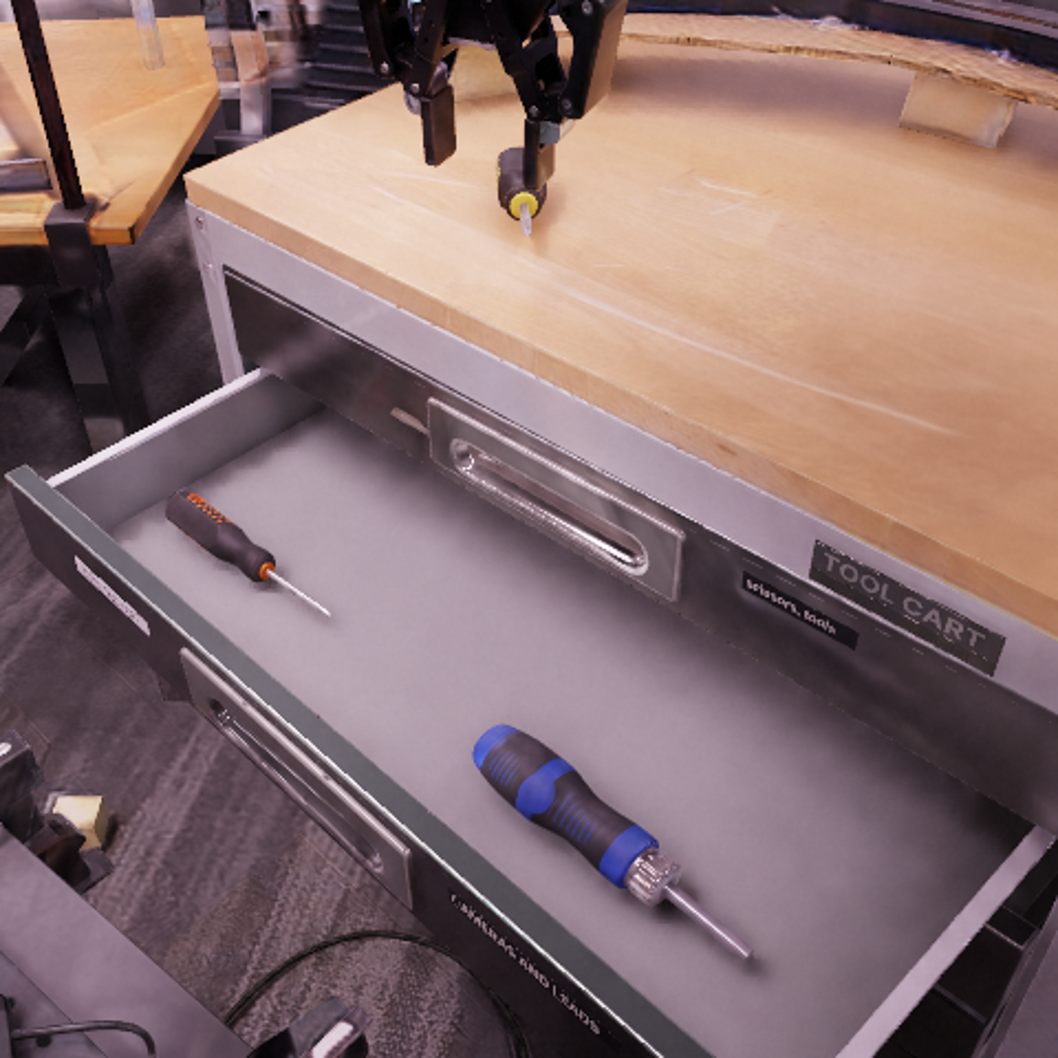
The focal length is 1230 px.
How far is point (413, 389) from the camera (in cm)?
78.6
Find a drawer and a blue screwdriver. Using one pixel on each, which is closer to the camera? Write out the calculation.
Drawer: pixel (525, 474), depth ~ 73.2 cm
Blue screwdriver: pixel (616, 847), depth ~ 63.4 cm
Depths: 63.4 < 73.2
Closer: blue screwdriver
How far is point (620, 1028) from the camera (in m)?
0.52
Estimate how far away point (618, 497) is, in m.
0.68
